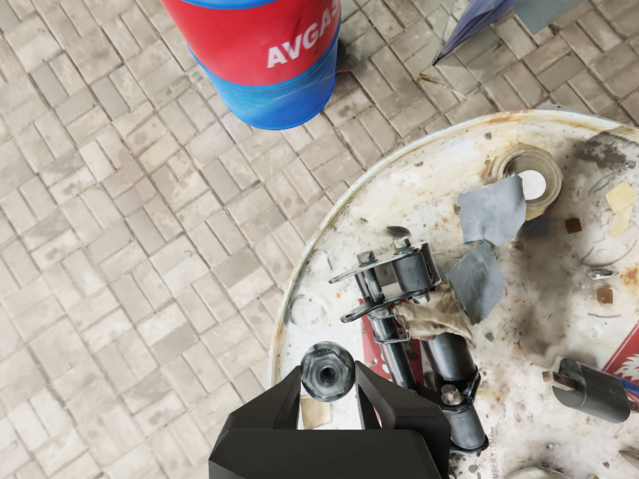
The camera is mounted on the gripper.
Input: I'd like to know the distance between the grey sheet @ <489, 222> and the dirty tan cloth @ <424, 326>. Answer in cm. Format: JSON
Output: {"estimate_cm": 14.4}
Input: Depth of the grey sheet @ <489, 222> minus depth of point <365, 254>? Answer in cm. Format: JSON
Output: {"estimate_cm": 5.8}
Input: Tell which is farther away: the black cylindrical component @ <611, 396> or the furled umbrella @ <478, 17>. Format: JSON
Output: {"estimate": "furled umbrella"}
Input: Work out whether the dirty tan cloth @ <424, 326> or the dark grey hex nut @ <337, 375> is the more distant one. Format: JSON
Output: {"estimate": "dirty tan cloth"}
